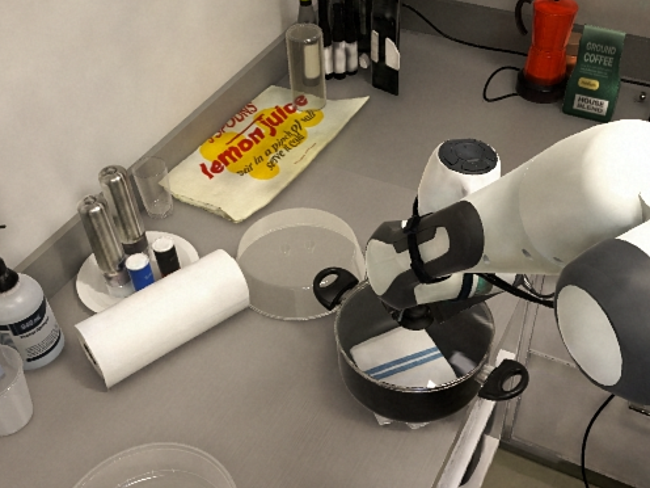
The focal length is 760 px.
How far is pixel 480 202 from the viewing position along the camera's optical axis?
2.187ft

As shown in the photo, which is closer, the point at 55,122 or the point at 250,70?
the point at 55,122

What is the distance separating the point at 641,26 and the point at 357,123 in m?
0.72

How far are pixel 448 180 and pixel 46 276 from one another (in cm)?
85.5

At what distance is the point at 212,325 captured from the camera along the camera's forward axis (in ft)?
4.40

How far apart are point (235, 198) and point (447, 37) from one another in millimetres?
807

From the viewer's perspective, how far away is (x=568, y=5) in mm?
1690

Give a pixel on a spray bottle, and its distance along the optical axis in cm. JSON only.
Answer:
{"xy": [20, 297], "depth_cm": 122.2}

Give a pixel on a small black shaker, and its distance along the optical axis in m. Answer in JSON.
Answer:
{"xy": [169, 266], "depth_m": 1.401}

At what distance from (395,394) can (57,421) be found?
0.55 m

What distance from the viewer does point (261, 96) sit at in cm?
186.7

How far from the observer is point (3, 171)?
4.159ft

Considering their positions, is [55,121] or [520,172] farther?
[55,121]

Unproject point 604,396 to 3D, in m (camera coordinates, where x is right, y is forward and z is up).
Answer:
(0.677, 1.816, -0.369)

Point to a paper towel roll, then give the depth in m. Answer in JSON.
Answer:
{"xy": [212, 301], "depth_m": 1.302}

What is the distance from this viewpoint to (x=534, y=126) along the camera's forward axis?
1.75m

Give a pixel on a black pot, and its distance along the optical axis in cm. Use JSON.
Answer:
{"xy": [431, 402], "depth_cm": 110.9}

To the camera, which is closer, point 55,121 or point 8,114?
point 8,114

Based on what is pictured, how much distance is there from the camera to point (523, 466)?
212.5cm

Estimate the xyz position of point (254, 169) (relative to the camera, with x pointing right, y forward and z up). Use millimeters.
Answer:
(-152, 1662, 160)

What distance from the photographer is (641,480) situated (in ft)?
6.39
